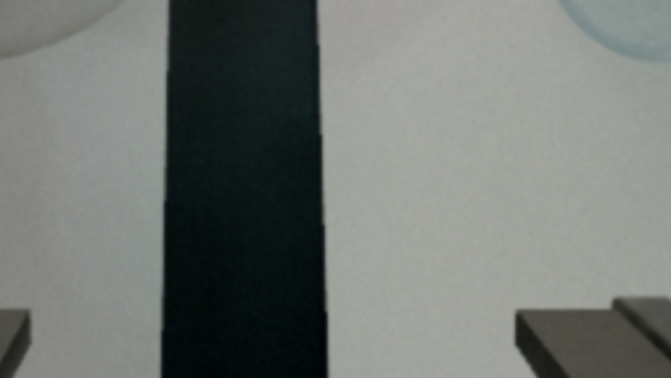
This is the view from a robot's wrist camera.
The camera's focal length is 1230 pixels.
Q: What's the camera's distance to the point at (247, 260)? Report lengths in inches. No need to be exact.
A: ~4 inches
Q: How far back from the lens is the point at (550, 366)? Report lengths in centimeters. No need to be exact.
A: ~8 centimeters
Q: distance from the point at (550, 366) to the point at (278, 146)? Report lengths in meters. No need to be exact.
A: ~0.03 meters
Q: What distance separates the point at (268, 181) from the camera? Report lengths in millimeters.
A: ~99 millimeters
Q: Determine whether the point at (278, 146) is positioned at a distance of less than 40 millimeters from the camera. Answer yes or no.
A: No
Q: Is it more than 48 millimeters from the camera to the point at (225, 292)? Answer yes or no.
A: Yes
